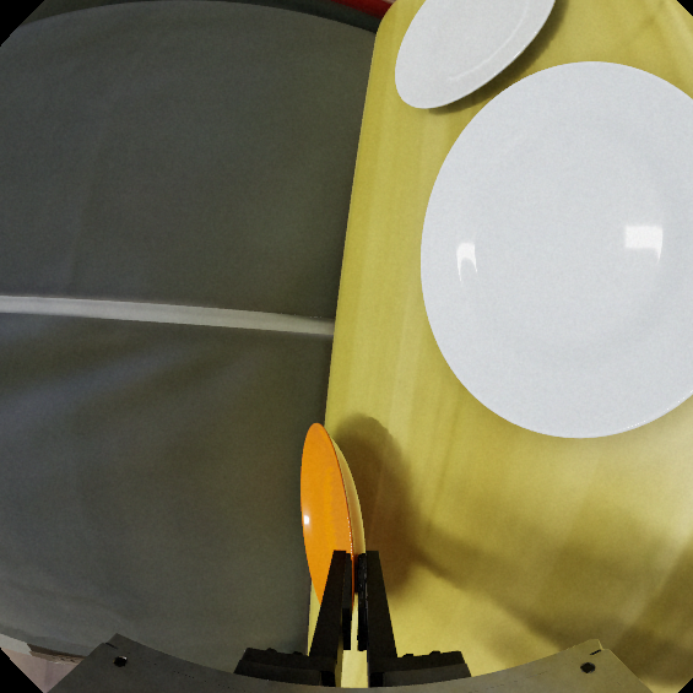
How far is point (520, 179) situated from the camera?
10.8 centimetres

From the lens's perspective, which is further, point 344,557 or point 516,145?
point 344,557

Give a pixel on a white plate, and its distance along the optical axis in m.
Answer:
(531, 281), 0.106 m

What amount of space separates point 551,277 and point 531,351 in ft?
0.092

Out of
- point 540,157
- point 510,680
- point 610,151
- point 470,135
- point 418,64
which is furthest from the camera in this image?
point 418,64

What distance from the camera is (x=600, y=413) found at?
0.242ft

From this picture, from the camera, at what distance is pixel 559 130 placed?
0.087m

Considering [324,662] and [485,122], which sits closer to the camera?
[324,662]

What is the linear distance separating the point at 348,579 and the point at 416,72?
0.295m

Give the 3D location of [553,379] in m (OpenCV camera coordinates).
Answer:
(0.070, 0.011, 0.093)

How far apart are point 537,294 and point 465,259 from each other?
0.041m

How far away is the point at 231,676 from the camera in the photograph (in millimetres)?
48

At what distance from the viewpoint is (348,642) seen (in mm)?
91

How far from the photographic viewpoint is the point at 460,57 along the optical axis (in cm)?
13.0

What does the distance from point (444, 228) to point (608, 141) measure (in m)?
0.087

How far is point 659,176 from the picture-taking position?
2.19 inches

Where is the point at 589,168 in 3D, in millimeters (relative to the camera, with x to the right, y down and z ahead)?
(85, -64, 79)

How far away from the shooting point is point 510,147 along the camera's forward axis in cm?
10.8
